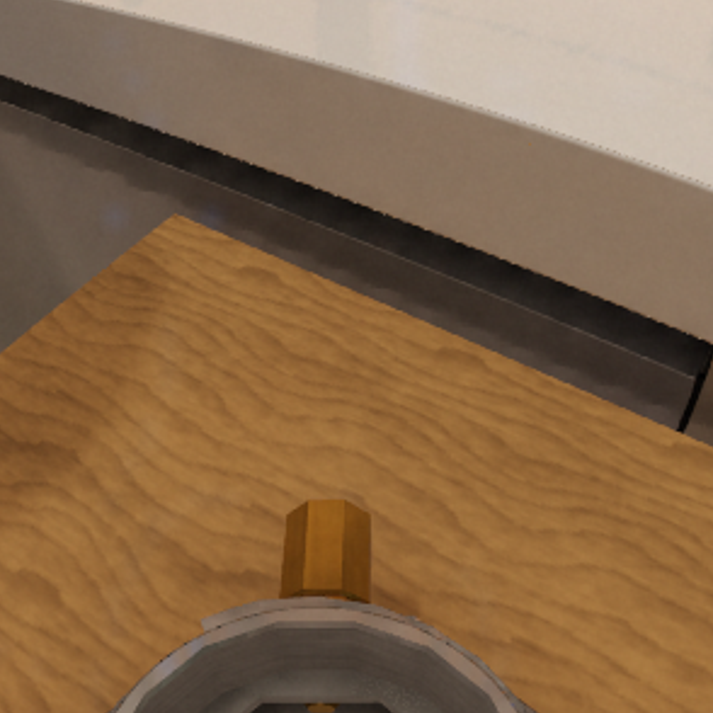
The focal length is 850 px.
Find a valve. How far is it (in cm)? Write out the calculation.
Pixel: (323, 568)
Edge pixels: (283, 547), (370, 552)
Size in pixels = sqrt((370 - 283)^2 + (552 - 547)^2) = 87 px
Real size ≈ 1.4 cm
Depth = focal length * real size / size in pixels = 850 * 1.4 / 87 = 13.7 cm
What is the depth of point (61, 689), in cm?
15.0
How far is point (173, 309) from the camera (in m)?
0.231
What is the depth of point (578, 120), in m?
0.178
